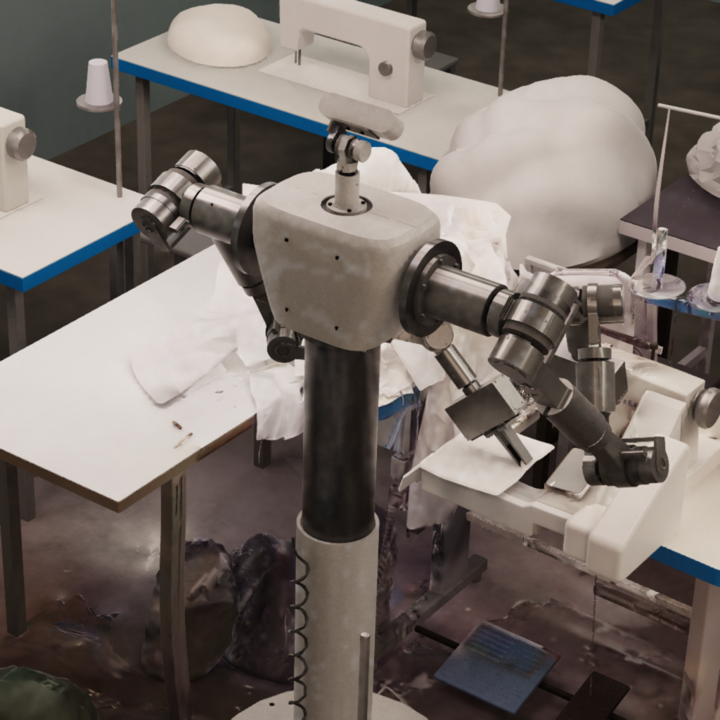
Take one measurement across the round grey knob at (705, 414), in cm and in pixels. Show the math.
Physical size ≈ 8.3 cm
Opposite edges: (705, 389), (705, 429)
Size in the image = 429 - 389 = 40 px
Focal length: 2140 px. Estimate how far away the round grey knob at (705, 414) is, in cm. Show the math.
Depth = focal length * physical size / size in the image = 2140 * 8.3 / 40 = 444.1 cm
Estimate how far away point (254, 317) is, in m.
4.863
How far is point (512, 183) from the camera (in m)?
5.482
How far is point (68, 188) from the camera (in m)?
5.623
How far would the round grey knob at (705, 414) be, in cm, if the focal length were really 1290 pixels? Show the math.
Depth = focal length * physical size / size in the image = 1290 * 8.3 / 40 = 267.7 cm
